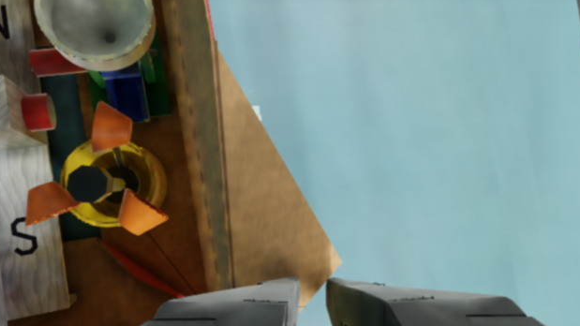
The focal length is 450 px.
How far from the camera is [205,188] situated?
0.549 feet

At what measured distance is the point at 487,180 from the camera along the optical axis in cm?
35.4

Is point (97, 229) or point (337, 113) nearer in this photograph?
point (97, 229)

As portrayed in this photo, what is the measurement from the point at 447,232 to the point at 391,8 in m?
0.176

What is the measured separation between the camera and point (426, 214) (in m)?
0.338

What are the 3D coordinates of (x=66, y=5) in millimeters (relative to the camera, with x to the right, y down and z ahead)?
(-100, -71, 203)

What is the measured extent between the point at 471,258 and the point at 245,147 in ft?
0.893

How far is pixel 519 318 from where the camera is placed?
8.4 centimetres

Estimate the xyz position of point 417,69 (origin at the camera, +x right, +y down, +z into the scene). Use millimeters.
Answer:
(98, -72, 348)

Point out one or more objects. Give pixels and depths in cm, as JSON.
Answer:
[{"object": "rotor", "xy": [111, 185], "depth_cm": 18.4}]

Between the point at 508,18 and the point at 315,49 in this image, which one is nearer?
the point at 315,49

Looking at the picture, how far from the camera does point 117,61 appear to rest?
0.192 meters

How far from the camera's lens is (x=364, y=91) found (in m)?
0.336

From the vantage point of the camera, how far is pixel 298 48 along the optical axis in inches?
12.85

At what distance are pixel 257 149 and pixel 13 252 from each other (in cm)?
18.6

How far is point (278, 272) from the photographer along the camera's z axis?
0.505 ft

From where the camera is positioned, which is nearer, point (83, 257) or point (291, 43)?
point (83, 257)

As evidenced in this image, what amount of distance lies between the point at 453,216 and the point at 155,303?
0.729ft
